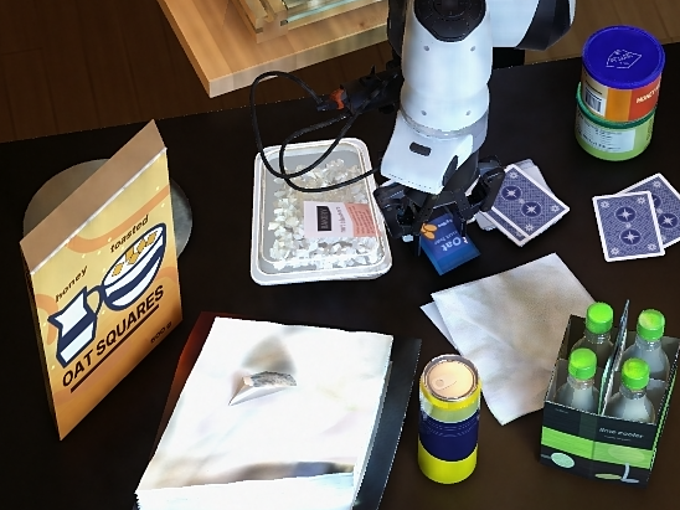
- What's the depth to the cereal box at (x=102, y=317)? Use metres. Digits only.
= 2.37
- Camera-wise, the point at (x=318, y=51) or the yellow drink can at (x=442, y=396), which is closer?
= yellow drink can at (x=442, y=396)
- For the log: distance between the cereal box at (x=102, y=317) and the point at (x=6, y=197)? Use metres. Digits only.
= 0.31
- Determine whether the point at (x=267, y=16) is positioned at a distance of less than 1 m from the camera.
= No
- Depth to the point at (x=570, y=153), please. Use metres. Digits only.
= 2.66
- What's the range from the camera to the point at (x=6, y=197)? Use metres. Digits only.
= 2.63
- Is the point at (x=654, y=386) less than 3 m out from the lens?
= Yes
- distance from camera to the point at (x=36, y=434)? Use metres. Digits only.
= 2.44
